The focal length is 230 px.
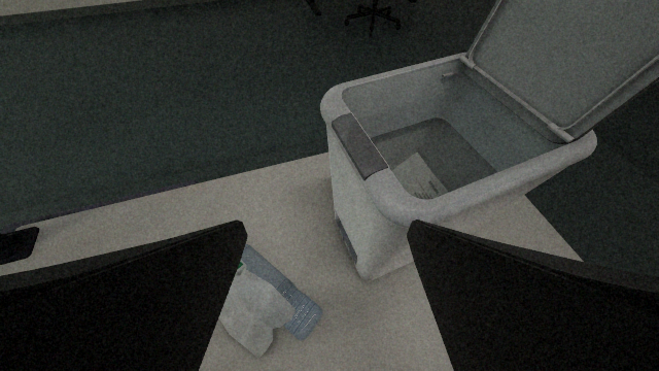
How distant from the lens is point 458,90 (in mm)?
330

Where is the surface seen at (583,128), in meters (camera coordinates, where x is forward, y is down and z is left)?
(0.208, -0.052, -0.230)

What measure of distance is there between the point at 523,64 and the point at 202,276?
1.077 feet

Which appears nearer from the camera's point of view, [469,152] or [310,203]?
[469,152]

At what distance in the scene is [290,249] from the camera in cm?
50.9

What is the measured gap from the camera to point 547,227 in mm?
540

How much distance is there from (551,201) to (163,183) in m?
2.47

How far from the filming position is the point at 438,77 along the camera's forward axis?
30.5 cm

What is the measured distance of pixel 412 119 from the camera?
35.6cm

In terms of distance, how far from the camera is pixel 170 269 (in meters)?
0.06

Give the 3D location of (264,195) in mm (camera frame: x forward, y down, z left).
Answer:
(583, 25, 166)

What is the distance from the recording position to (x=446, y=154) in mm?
419

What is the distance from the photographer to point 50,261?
1.621 feet

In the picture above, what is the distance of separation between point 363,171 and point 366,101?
0.13 metres

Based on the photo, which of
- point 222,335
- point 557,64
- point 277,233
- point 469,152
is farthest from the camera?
point 277,233

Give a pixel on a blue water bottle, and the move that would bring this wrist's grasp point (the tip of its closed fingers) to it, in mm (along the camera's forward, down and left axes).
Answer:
(258, 264), offset (336, 132, 134)

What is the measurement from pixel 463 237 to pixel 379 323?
1.470 feet

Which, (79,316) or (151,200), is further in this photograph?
(151,200)
